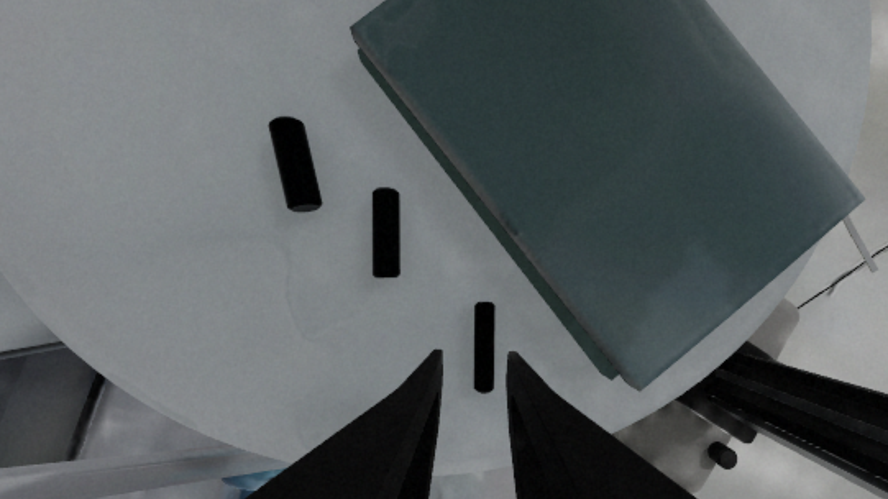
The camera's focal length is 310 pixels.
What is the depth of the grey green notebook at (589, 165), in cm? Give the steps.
Real size ≈ 14.8 cm
Edge pixels: (497, 237), (744, 47)
Apparent size = sqrt((744 - 497)^2 + (237 - 47)^2) = 312 px
Distance from the camera = focal length * real size / apparent size = 310 * 14.8 / 312 = 14.7 cm
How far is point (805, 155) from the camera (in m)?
0.15
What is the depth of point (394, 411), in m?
0.07
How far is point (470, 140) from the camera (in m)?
0.14
